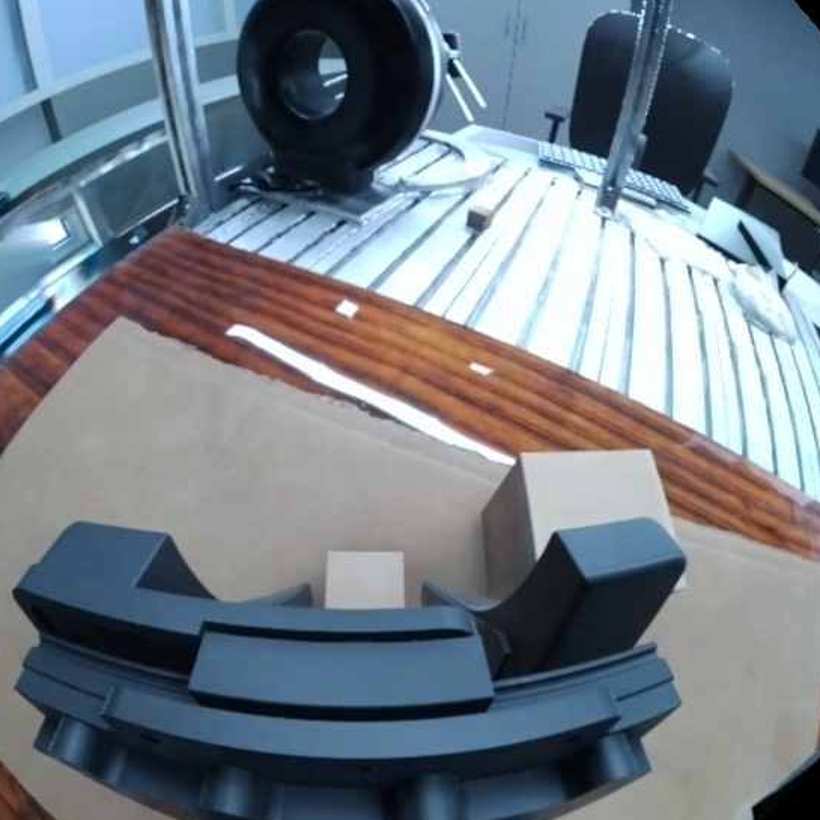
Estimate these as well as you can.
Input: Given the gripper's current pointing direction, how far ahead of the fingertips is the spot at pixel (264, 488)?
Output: Roughly 52 mm.
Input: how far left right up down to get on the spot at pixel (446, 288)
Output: Right 63 mm, then up 90 mm.
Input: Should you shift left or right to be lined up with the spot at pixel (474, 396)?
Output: Right.
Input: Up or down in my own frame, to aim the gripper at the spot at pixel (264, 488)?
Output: Up.
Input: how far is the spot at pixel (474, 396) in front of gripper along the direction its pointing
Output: Roughly 109 mm.
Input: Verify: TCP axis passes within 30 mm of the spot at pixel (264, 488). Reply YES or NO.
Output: NO.
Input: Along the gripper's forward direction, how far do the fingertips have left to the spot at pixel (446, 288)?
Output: Roughly 203 mm.
